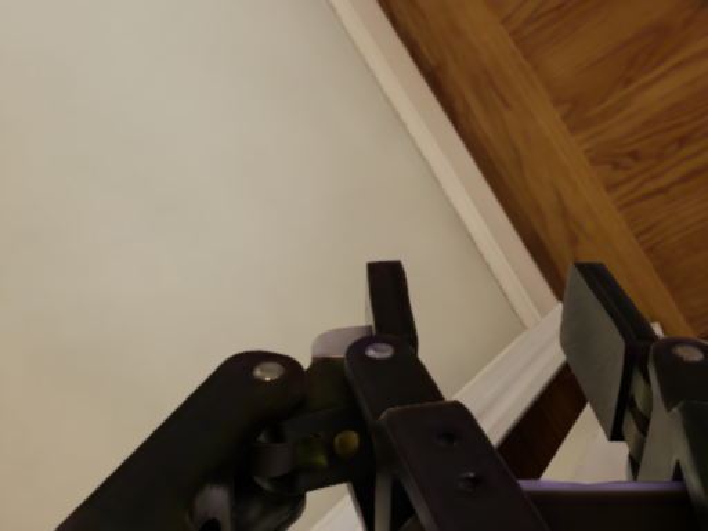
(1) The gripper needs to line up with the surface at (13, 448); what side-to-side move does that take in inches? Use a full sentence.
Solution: The horizontal offset in the image from the tool tip to the surface at (13, 448) is 8.4 inches to the left.
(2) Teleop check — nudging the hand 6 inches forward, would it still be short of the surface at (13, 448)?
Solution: yes
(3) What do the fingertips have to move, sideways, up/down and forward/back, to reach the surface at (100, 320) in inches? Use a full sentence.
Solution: Your fingertips get to the surface at (100, 320) if you move the hand 7.6 inches to the left, 6.1 inches down and 11.6 inches forward.
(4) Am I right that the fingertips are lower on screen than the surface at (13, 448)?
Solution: No.
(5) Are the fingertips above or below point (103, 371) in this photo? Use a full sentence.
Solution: In the photo, the fingertips are above point (103, 371).
